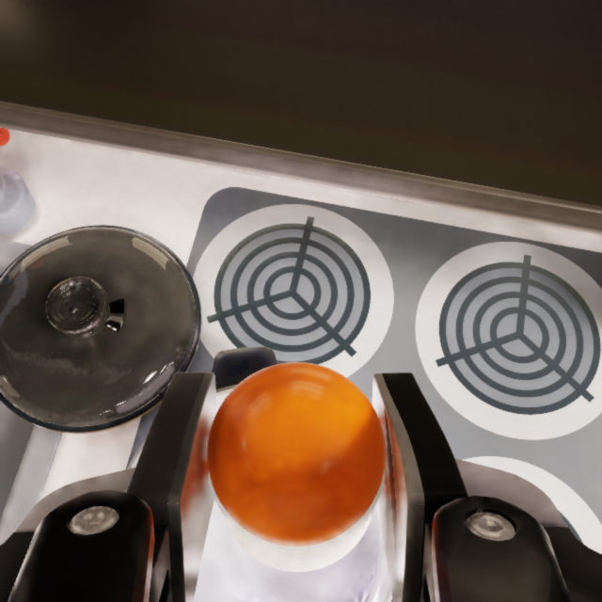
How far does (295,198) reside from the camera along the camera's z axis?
38.8cm

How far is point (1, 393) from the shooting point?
1.088 feet

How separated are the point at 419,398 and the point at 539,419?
26.9 cm

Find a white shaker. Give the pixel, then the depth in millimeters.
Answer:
(310, 430), 89 millimeters

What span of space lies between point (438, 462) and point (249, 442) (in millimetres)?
26

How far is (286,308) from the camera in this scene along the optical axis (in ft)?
1.184

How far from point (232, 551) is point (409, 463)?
0.257 meters

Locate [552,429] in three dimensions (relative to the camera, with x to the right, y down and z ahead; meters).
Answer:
(0.135, 0.069, 0.336)

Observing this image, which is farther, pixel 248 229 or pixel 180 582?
pixel 248 229

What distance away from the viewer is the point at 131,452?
1.085ft

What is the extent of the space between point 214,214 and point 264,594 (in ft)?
0.697

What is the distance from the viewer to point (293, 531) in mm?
89

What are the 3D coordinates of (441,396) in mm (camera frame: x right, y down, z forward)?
(77, 52, 343)

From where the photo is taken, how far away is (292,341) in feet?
1.160

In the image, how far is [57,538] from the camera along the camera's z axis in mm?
62

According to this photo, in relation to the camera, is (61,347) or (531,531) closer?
(531,531)

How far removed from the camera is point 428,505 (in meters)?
0.073

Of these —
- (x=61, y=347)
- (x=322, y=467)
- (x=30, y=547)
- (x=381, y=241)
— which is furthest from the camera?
(x=381, y=241)
